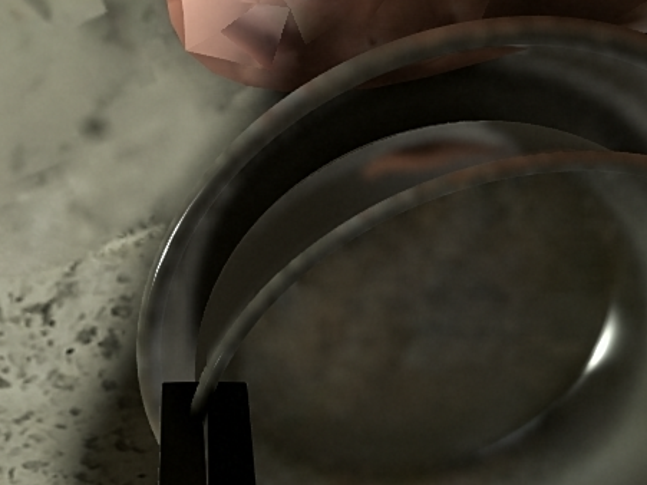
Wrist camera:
Which sits further from the lens, the spot at pixel (x=52, y=312) or the spot at pixel (x=561, y=134)? Format: JSON
=> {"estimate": "spot at pixel (x=52, y=312)"}
Please report the distance between the lens and the spot at pixel (x=634, y=237). In cm, please. Format: JSON
=> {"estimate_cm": 15.8}
How much distance separates the camera from the spot at pixel (x=286, y=13)? In cm, please. Format: JSON
=> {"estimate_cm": 11.8}
Check: the spot at pixel (x=378, y=3) nearer than 7.8 centimetres to camera? Format: JSON
=> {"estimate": false}
